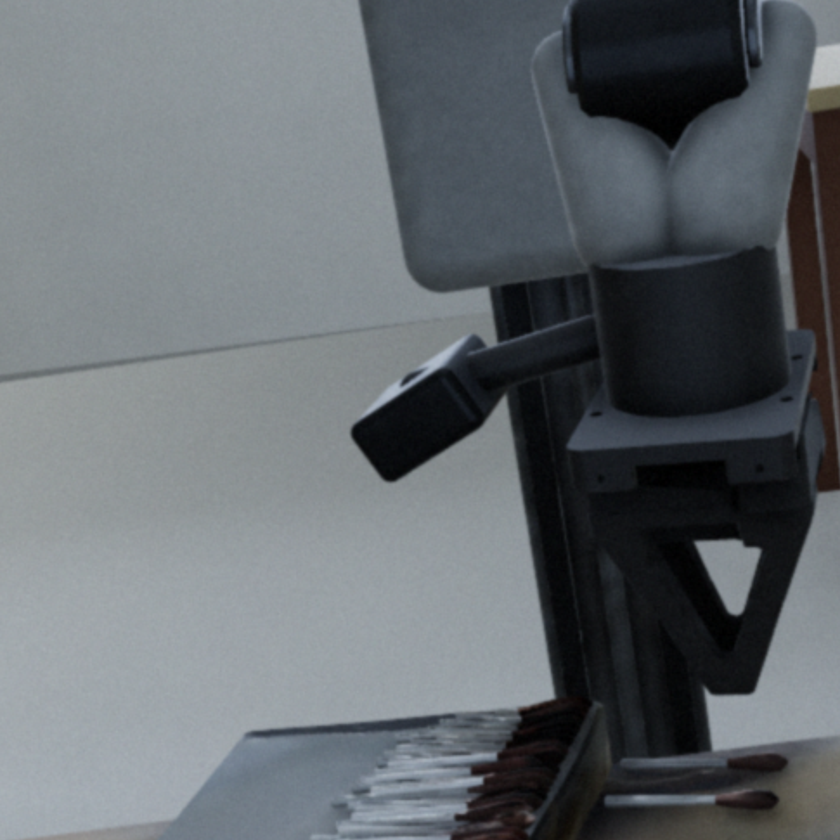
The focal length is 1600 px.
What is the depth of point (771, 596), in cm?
49.0
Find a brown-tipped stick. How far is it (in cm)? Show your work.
Location: (771, 762)
Endpoints: (620, 762), (787, 762)
Size in pixels = 787 − 620 = 167 px
True size ≈ 5.6 cm
Distance from the camera = focal length × true size ÷ size in pixels = 1600 × 5.6 ÷ 167 = 53.7 cm
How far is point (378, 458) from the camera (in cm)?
50.9
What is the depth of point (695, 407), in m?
0.47
